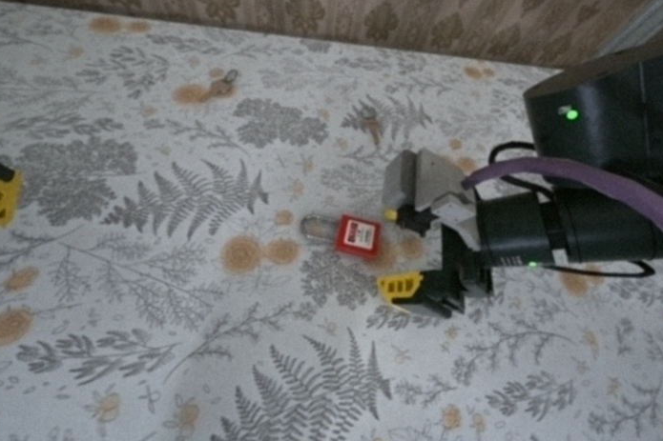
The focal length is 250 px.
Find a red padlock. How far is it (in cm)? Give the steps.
Location: (365, 237)
Edge pixels: (300, 223), (378, 242)
Span in pixels = √((378 - 300)² + (242 - 223)²) = 80 px
Actual span ≈ 8.8 cm
Depth = focal length · actual span / span in pixels = 250 · 8.8 / 80 = 27.5 cm
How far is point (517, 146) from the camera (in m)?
0.188
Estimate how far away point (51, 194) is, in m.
0.245
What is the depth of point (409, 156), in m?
0.178
